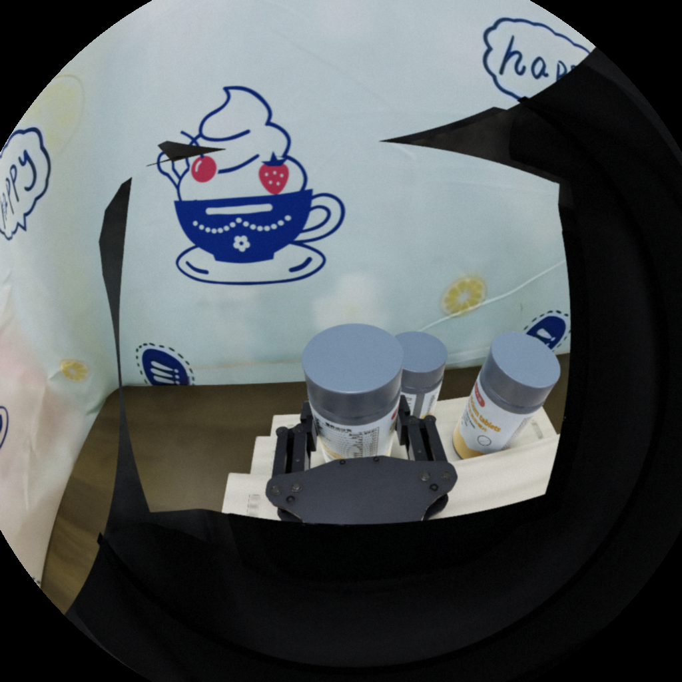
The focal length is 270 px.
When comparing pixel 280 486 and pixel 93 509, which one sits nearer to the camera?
pixel 280 486

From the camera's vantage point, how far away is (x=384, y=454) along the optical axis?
167 millimetres

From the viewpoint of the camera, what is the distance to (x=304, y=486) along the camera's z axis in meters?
0.111

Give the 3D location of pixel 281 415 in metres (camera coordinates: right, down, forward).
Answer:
(-0.070, 0.088, 0.302)

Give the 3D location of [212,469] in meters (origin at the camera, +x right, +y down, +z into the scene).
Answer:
(-0.162, 0.162, 0.287)

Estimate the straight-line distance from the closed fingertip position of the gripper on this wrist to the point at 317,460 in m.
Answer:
0.076

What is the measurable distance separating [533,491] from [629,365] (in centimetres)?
19.8

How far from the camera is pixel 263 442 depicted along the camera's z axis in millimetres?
231

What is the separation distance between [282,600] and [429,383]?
0.206 meters

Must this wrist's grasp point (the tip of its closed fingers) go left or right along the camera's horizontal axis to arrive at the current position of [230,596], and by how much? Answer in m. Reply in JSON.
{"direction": "left", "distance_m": 0.016}

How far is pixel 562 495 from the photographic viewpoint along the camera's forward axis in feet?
0.052

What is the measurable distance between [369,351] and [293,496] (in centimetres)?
7.9

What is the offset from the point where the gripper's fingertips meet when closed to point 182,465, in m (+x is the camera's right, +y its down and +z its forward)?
(-0.220, 0.122, 0.110)

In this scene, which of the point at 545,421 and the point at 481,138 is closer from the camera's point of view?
the point at 481,138

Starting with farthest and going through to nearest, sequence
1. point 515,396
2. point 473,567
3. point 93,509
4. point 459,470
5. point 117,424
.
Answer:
1. point 117,424
2. point 93,509
3. point 459,470
4. point 515,396
5. point 473,567

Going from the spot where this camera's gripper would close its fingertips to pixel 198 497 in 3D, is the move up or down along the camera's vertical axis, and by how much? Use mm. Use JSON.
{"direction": "down", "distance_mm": 146}

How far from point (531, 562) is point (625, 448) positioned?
0.40 inches

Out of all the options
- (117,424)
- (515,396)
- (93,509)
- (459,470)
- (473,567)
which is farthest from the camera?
(117,424)

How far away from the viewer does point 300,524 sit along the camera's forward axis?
1.7 centimetres

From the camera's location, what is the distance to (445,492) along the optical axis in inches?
3.94

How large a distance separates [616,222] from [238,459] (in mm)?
361

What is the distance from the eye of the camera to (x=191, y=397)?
381mm

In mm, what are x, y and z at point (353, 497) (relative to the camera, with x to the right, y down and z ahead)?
(5, 69, 104)

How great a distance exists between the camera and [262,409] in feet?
1.181

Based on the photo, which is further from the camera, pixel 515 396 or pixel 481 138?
pixel 515 396

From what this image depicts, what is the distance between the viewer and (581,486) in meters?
0.010

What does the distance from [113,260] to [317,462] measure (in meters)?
0.229
